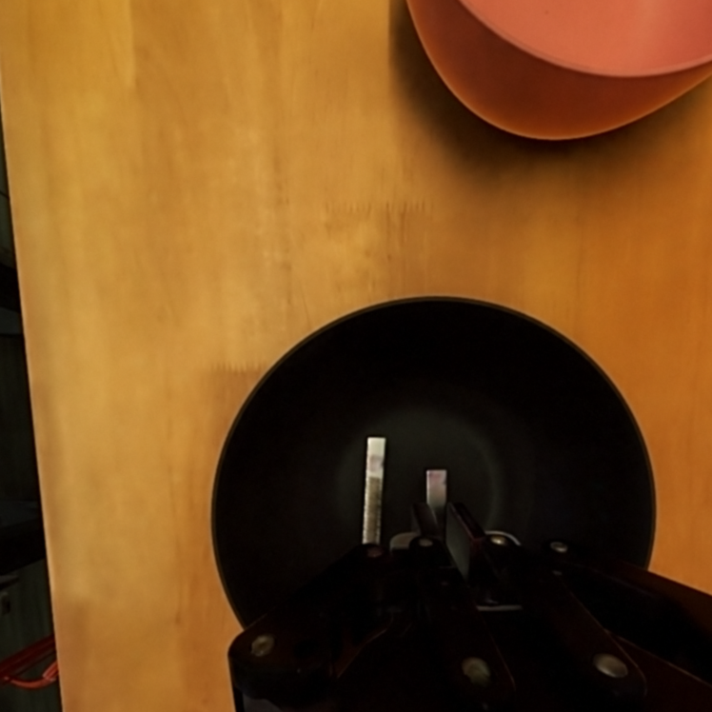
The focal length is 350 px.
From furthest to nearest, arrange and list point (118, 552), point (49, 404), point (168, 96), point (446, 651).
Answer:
point (168, 96)
point (49, 404)
point (118, 552)
point (446, 651)

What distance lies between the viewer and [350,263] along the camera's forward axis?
8.33 inches

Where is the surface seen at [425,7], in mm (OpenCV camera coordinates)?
(28, -120, 179)

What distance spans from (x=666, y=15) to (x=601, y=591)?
274 mm

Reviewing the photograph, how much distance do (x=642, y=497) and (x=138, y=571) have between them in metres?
0.25

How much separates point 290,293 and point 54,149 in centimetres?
14.1

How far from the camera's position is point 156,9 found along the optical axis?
242 millimetres

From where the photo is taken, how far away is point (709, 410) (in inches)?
7.38

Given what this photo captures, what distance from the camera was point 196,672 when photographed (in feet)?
0.53

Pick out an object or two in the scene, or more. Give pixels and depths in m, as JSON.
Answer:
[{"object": "bar", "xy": [372, 464], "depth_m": 0.172}]

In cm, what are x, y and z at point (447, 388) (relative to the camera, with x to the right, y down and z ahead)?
(4.9, 2.5, 18.5)

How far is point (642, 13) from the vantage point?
0.753ft

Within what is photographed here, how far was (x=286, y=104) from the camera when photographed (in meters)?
0.23

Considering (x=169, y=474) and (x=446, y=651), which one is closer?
(x=446, y=651)

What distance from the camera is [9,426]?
0.93 metres

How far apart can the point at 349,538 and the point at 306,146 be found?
210mm

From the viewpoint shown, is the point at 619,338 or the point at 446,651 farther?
the point at 619,338

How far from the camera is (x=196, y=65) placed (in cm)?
23.6
